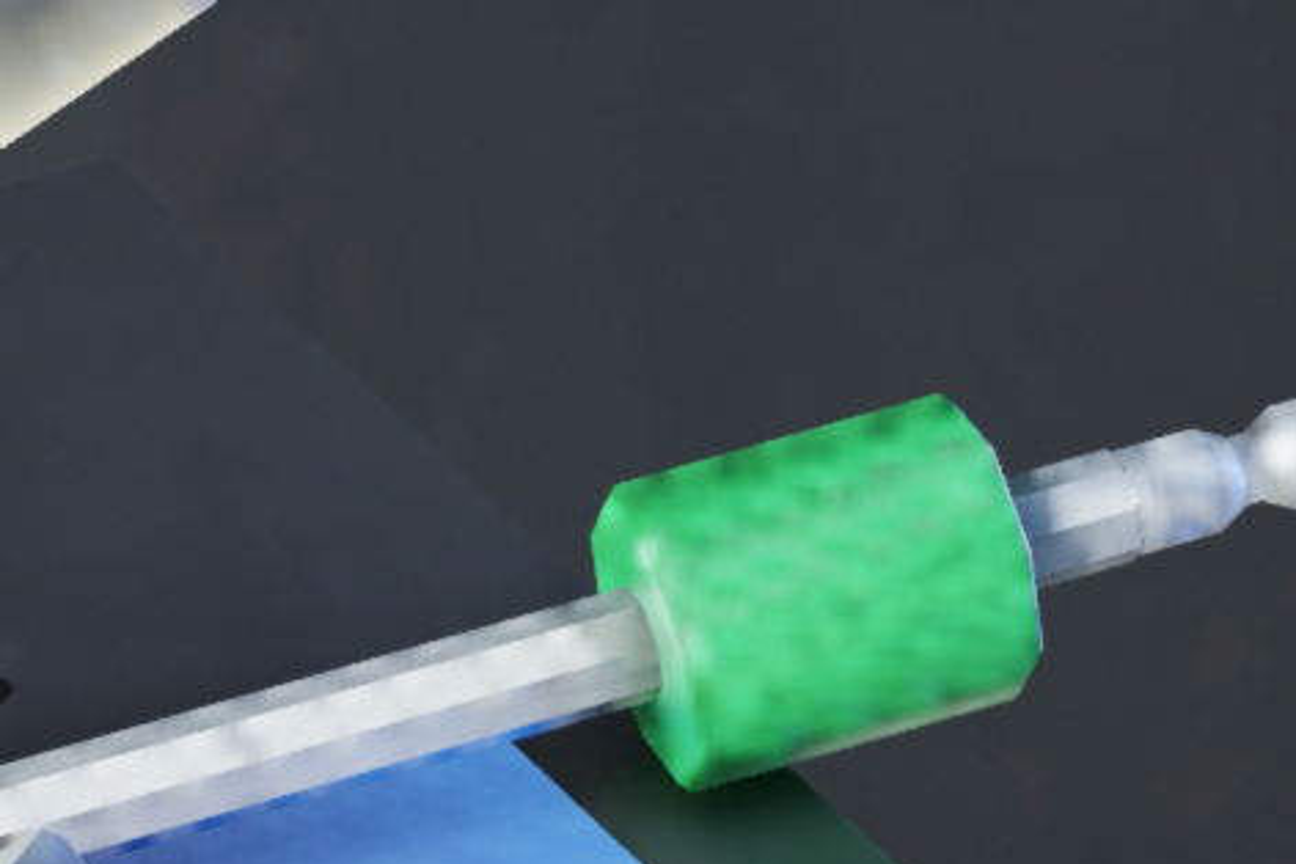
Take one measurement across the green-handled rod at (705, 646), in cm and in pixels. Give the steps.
Real size ≈ 2.0 cm
Opposite edges: (656, 473), (743, 778)
Size in the image = √((743 − 656)² + (778 − 473)²) = 317 px
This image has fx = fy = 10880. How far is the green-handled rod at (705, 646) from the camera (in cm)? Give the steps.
Depth = focal length × real size / size in the image = 10880 × 2.0 / 317 = 68.6 cm
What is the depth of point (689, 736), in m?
0.69
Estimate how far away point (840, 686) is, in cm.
69.5
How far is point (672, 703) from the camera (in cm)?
69.6
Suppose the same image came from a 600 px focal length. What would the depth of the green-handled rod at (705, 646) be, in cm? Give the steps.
Depth = focal length × real size / size in the image = 600 × 2.0 / 317 = 3.8 cm
